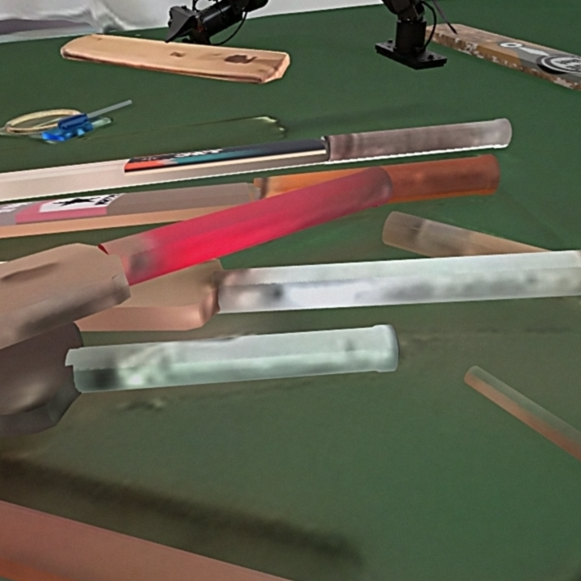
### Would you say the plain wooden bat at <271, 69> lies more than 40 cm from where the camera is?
yes

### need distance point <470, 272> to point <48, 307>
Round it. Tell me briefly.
Roughly 29 cm.

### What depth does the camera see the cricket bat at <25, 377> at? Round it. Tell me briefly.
The camera is 33 cm from the cricket bat at <25, 377>.

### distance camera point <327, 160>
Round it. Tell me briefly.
Approximately 62 cm.

